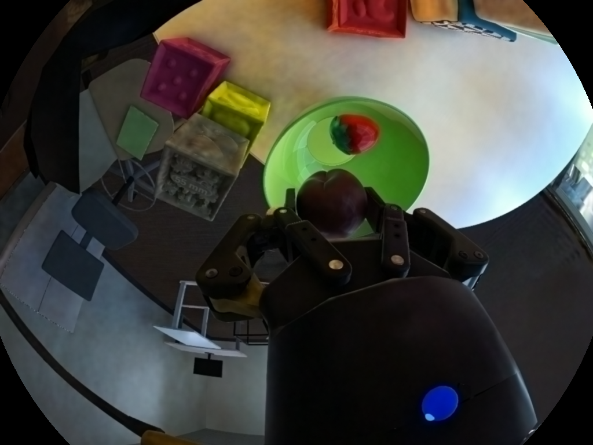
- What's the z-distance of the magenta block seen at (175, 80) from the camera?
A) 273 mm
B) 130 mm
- B
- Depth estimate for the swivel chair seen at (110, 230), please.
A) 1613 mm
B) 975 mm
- B
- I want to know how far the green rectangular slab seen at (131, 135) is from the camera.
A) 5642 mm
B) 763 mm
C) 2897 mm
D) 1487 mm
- B
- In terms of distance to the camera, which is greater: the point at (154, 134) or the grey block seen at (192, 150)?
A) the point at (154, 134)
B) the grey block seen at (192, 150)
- A
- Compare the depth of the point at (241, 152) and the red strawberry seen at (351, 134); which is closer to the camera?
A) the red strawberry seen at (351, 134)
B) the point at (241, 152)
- B
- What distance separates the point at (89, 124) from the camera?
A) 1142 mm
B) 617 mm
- B
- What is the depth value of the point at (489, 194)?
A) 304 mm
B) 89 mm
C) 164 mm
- A
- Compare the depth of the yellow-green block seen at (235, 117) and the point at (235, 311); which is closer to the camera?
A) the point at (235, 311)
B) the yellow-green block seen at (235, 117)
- A
